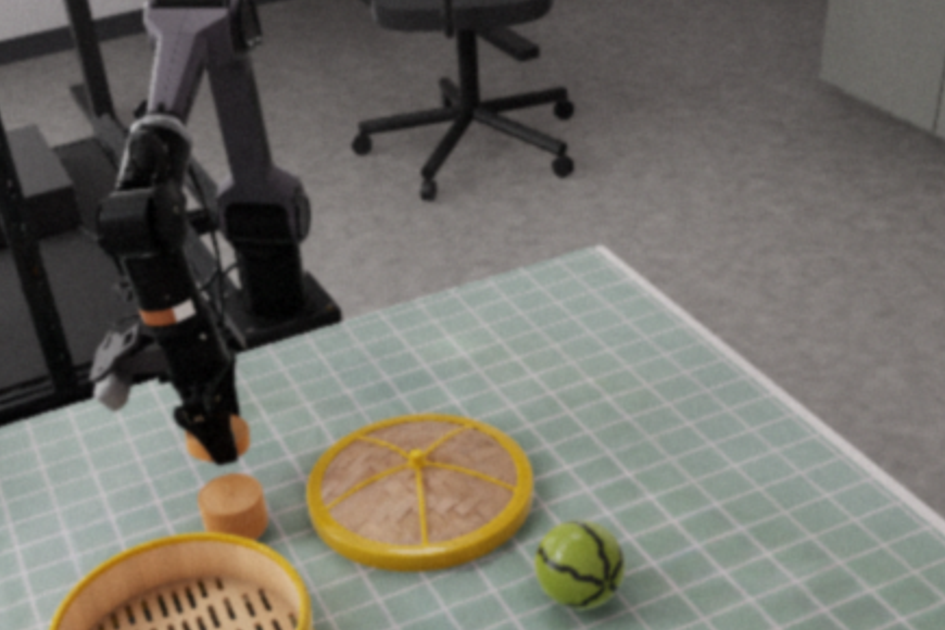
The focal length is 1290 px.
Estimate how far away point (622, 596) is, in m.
1.122
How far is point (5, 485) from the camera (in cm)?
132.9
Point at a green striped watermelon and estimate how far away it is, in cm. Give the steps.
Position in the image: (572, 561)
Opposite edges: (548, 532), (612, 596)
Apparent size = √((612 − 548)² + (596 − 532)²) = 91 px
Real size ≈ 7.5 cm
Depth = focal length × real size ÷ apparent size = 1290 × 7.5 ÷ 91 = 106.3 cm
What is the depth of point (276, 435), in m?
1.354
